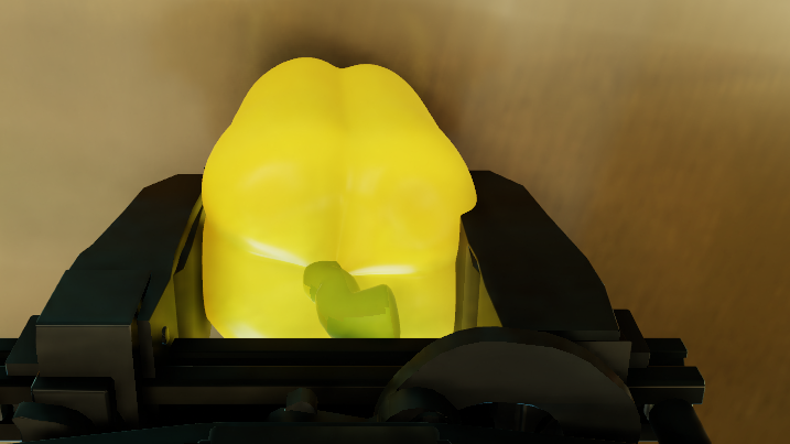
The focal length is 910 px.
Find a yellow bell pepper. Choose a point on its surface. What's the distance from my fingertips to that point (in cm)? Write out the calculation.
Where the fingertips would meet: pixel (333, 231), depth: about 16.1 cm
Yellow bell pepper: pixel (300, 190), depth: about 13.3 cm
Ahead = object depth - fingertip depth = 13.3 - 16.1 = -2.8 cm
Right of the fingertips: about -0.4 cm
Down from the fingertips: about -0.9 cm
Straight-line distance = sqrt(ahead^2 + right^2 + down^2) = sqrt((-2.8)^2 + (-0.4)^2 + (-0.9)^2) = 3.0 cm
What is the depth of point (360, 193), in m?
0.13
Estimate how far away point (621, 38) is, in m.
0.18
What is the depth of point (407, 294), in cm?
14.1
